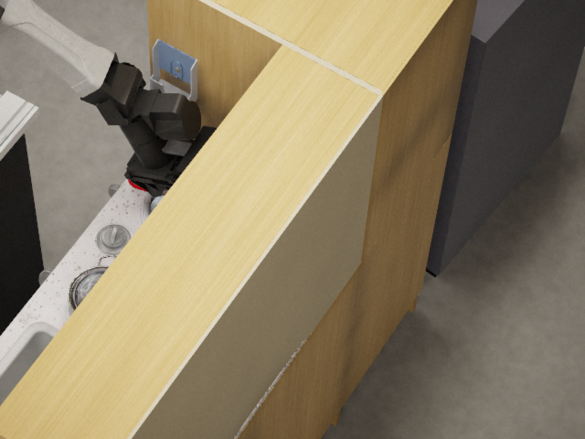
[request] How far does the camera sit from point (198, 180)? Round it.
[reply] 2.6 meters
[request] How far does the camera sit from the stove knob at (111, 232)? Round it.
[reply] 3.1 meters
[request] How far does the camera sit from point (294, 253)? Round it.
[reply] 2.7 meters
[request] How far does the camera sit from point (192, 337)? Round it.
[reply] 2.5 meters
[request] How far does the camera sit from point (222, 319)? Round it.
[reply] 2.5 meters
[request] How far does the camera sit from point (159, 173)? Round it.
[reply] 3.0 meters
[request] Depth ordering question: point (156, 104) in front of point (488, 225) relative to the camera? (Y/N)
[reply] Y
